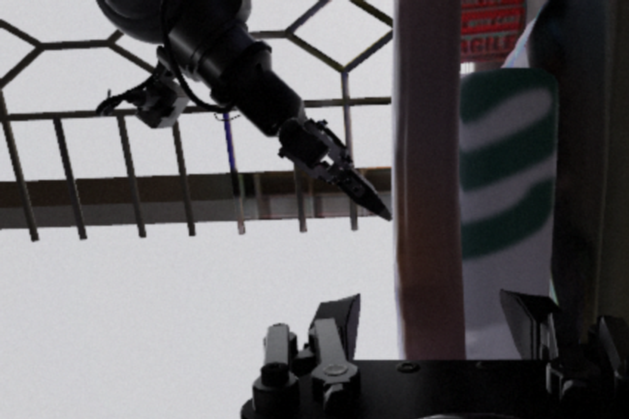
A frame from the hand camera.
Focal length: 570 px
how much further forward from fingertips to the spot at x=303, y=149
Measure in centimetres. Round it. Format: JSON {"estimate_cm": 26}
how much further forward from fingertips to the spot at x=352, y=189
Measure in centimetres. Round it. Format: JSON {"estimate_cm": 29}
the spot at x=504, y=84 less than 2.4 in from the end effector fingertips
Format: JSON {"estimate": false}
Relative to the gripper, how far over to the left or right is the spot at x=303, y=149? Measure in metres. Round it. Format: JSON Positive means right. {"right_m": -0.10}
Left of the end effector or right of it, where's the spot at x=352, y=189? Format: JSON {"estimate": "left"}
